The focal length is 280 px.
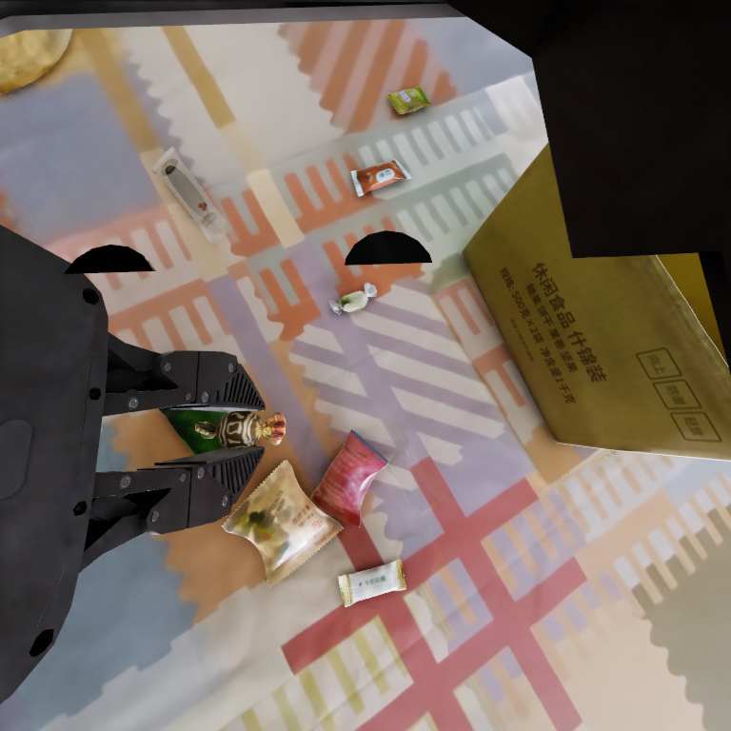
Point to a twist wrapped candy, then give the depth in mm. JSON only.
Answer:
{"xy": [354, 300], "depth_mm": 289}

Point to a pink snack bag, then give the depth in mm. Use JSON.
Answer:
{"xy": [345, 497], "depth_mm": 236}

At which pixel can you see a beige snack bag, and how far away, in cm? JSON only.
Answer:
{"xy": [268, 520], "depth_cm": 22.8}

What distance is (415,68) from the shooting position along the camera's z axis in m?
0.370

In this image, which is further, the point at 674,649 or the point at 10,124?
the point at 10,124

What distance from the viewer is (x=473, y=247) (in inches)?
11.87

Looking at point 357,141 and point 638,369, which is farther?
point 357,141

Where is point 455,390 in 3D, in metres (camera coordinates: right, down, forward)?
(0.094, 0.026, 0.298)

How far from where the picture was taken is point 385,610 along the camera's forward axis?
25.4 centimetres

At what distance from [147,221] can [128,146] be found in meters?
0.093

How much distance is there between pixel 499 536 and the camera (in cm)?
27.6

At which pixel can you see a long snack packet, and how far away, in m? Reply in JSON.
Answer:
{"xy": [171, 164], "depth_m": 0.290}

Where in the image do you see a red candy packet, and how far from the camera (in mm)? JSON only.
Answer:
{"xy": [363, 185], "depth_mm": 320}

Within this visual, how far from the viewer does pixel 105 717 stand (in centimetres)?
22.0

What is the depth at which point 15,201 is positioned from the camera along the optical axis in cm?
28.3

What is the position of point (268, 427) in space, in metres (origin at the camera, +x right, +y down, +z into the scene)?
(-0.065, 0.042, 0.192)

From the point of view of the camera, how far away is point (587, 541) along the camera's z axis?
0.935 ft

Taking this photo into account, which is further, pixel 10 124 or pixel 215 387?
pixel 10 124

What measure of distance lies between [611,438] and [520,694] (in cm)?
24.3

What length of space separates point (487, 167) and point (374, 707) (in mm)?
566

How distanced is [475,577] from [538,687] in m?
0.106

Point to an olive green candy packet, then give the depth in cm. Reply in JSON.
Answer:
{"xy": [401, 99], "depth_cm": 34.7}

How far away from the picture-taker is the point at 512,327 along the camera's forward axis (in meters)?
0.291
